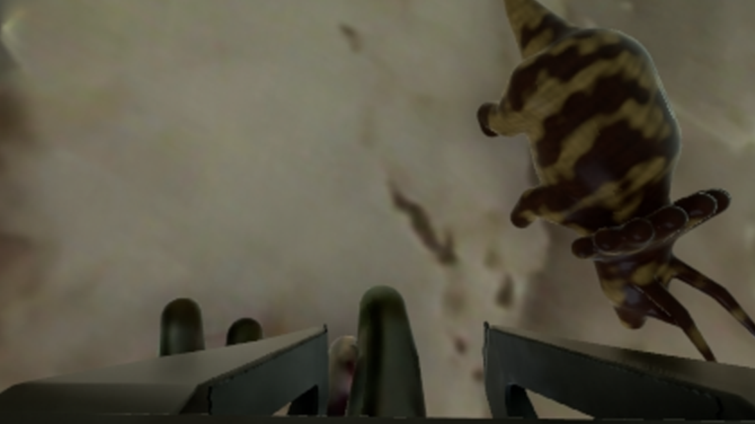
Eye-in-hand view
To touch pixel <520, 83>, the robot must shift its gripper 3.4 centimeters to the right, 7.3 centimeters up and 1.8 centimeters forward.
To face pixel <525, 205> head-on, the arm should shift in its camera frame up.
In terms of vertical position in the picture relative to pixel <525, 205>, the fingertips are further down.
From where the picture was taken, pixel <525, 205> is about 13.0 centimeters away.
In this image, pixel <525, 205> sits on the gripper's right.
